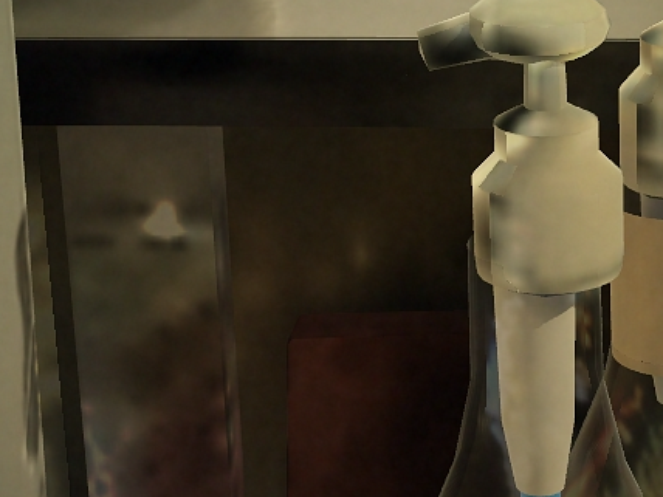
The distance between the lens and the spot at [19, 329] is 70.7 cm.
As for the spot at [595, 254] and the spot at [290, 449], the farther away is the spot at [290, 449].
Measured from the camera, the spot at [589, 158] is 57.2 cm away.
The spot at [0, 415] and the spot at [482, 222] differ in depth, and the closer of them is the spot at [482, 222].
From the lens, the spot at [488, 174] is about 57.6 cm away.
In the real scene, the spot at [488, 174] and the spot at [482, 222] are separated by 1.1 cm, point to point.
